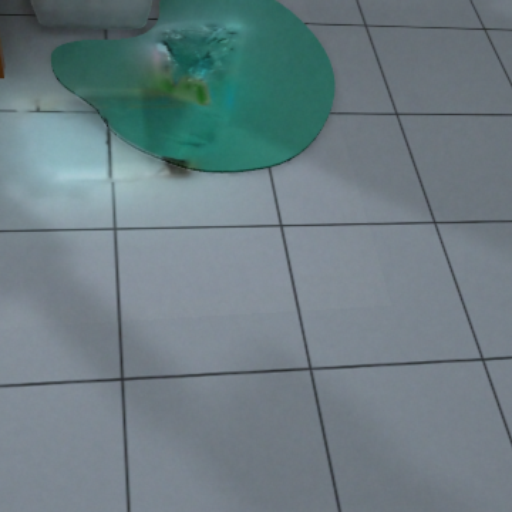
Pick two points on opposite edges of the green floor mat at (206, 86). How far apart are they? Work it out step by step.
Physical size: about 56.8 cm
Endpoints: (62, 86), (335, 86)
Size in pixels = 335 - 62 = 273 px
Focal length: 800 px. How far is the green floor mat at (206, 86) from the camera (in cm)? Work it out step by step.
Depth = focal length * physical size / size in pixels = 800 * 56.8 / 273 = 166.4 cm
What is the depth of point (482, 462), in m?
1.24
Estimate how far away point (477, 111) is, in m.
1.75
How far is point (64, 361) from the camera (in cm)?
124.8
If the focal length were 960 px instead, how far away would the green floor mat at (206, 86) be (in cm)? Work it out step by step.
Depth = focal length * physical size / size in pixels = 960 * 56.8 / 273 = 199.7 cm
